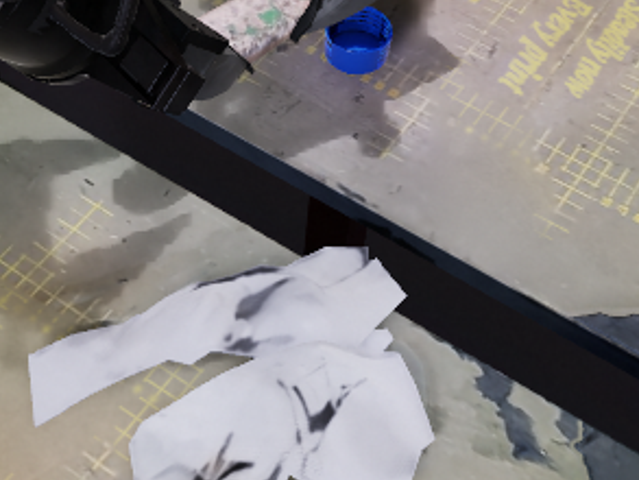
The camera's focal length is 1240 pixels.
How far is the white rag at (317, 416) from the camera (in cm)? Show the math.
Real size ≈ 14.3 cm
Edge pixels: (133, 437), (422, 405)
Size in pixels = √((422 - 133)² + (437 - 405)²) = 291 px
Distance = focal length · real size / size in pixels = 1240 · 14.3 / 291 = 60.9 cm
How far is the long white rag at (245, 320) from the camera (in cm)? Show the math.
Real size ≈ 19.6 cm
Edge pixels: (30, 374), (396, 283)
Size in pixels = √((396 - 30)² + (374 - 283)²) = 377 px
Distance = focal length · real size / size in pixels = 1240 · 19.6 / 377 = 64.5 cm
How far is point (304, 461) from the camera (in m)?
0.590
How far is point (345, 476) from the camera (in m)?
0.589
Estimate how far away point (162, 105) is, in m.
0.478
